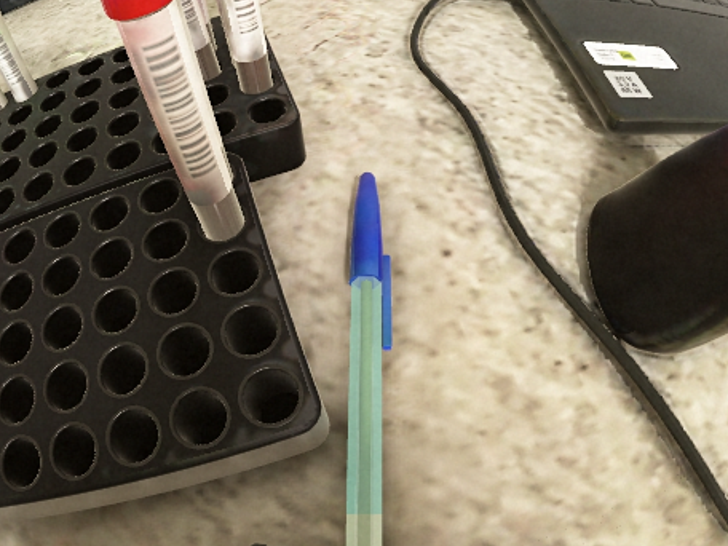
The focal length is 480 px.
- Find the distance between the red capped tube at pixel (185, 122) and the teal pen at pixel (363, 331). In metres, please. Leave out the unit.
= 0.071
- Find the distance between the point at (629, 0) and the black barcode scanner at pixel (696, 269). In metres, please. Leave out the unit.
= 0.204
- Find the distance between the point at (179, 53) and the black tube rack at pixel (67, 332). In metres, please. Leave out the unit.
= 0.095
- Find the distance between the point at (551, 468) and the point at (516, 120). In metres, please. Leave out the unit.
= 0.137
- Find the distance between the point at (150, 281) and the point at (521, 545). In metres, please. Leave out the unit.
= 0.123
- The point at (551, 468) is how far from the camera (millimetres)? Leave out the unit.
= 119
